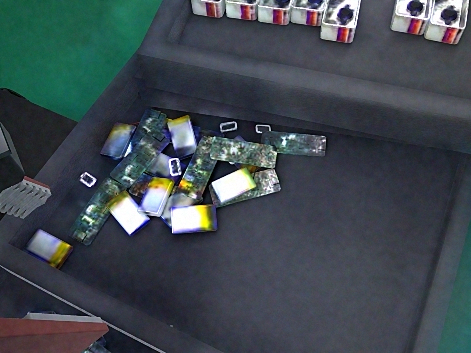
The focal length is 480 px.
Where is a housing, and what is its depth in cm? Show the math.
Pixel: (334, 27)
Edge pixels: (323, 16), (356, 22)
Apparent size = sqrt((356 - 323)^2 + (22 - 16)^2) = 34 px
True size ≈ 2.3 cm
Depth = focal length * true size / apparent size = 480 * 2.3 / 34 = 32.5 cm
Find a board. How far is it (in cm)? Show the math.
Pixel: (310, 142)
Edge pixels: (260, 140), (325, 146)
Apparent size = sqrt((325 - 260)^2 + (146 - 140)^2) = 65 px
True size ≈ 5.0 cm
Depth = focal length * true size / apparent size = 480 * 5.0 / 65 = 36.9 cm
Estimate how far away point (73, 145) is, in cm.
35.3
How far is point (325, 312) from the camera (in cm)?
30.8
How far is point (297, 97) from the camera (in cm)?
29.6
